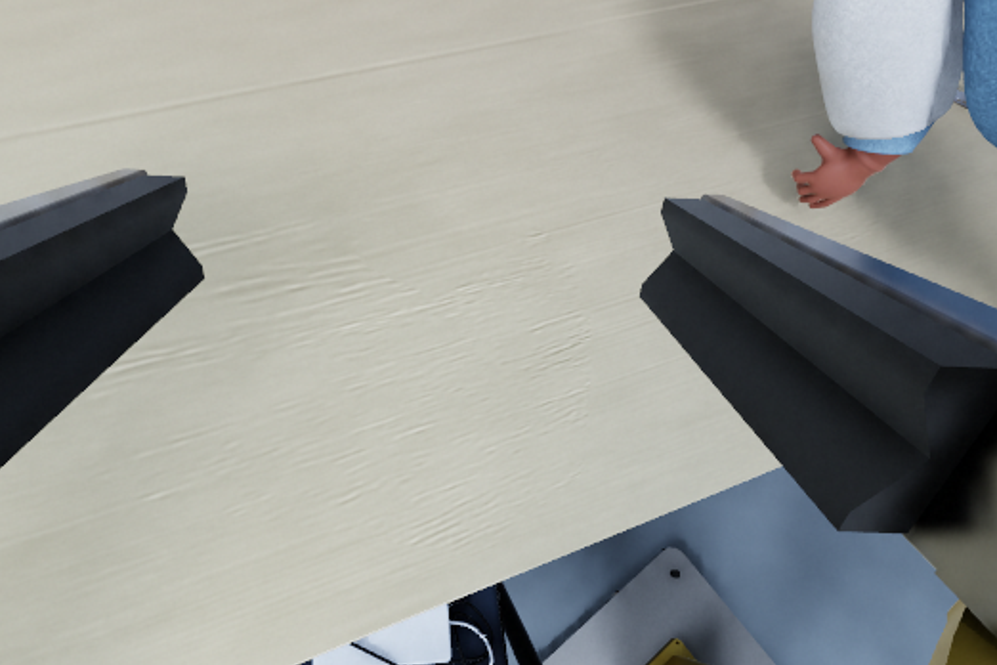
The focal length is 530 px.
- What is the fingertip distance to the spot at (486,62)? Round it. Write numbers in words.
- forty-two centimetres
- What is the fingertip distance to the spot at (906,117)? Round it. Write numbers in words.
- forty centimetres
